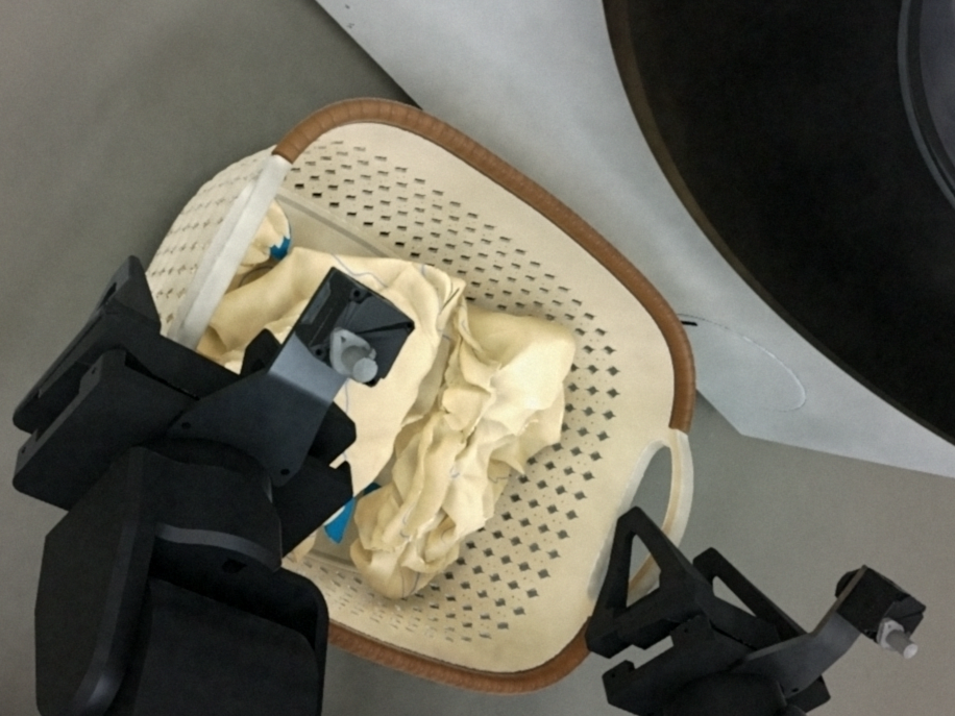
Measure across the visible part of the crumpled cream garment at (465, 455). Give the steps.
Actual size ≈ 18.2 cm
Edge pixels: (396, 598), (534, 316)
Apparent size = √((534 − 396)² + (598 − 316)²) = 314 px
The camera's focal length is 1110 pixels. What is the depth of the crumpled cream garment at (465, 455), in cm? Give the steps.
Distance = focal length × actual size ÷ apparent size = 1110 × 18.2 ÷ 314 = 64.3 cm
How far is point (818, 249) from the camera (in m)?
0.46
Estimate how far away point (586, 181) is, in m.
0.60
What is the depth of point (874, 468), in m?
0.97
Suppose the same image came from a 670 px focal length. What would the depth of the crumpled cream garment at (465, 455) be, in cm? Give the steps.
Distance = focal length × actual size ÷ apparent size = 670 × 18.2 ÷ 314 = 38.8 cm
